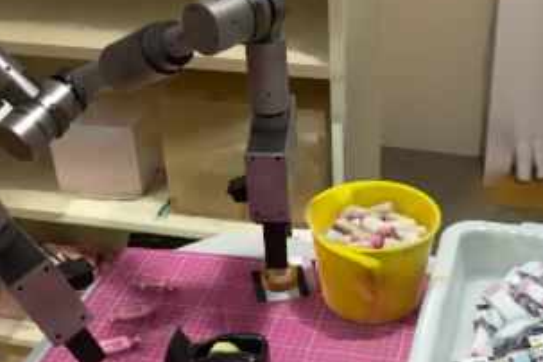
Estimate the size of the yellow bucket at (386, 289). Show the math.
Physical span: about 17.9 cm
Edge pixels: (372, 181), (372, 322)
Apparent span = 322 - 181 = 141 px
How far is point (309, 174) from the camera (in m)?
1.600
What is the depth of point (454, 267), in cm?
100.8
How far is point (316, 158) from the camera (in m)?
1.578
